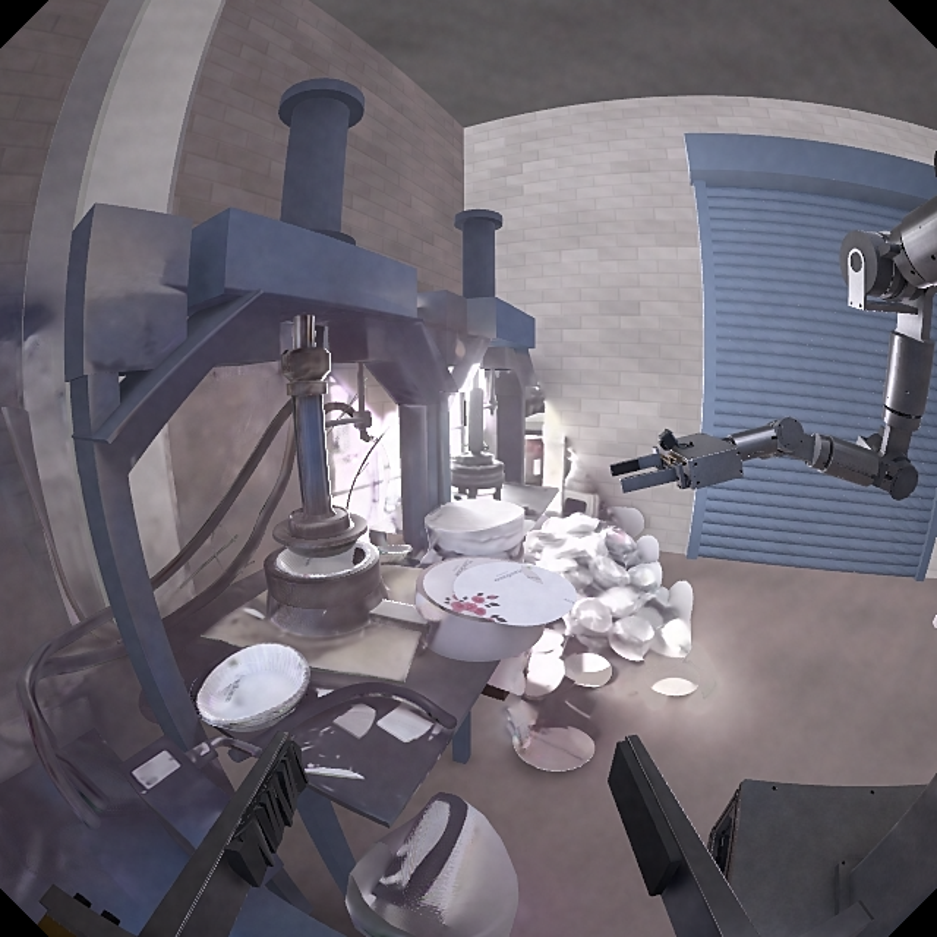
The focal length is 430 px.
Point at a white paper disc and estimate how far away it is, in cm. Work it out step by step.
Location: (530, 603)
Opposite edges: (454, 587), (576, 600)
Span in pixels = √((576 − 454)² + (600 − 587)²) = 123 px
Physical span ≈ 19.2 cm
Depth = focal length × physical span / span in pixels = 430 × 19.2 / 123 = 67.1 cm
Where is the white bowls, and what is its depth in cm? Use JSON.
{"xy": [636, 627], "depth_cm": 150.7}
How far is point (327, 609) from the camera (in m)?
0.615
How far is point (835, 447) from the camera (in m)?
0.554
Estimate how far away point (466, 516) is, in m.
0.944
